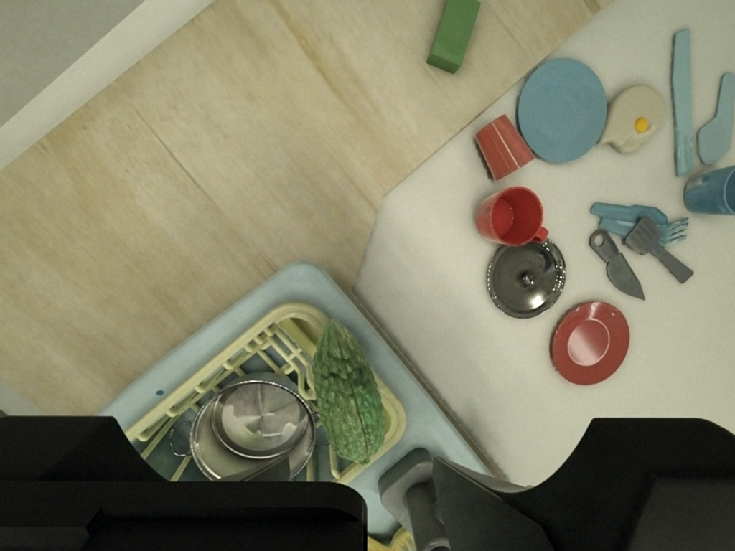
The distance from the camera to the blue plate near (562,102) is 332 millimetres.
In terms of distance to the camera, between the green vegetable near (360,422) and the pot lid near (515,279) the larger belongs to the pot lid.
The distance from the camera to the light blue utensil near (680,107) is 352 millimetres.
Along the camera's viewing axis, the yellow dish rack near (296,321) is 261 millimetres out.
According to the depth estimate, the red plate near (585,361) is 378 millimetres from the camera.
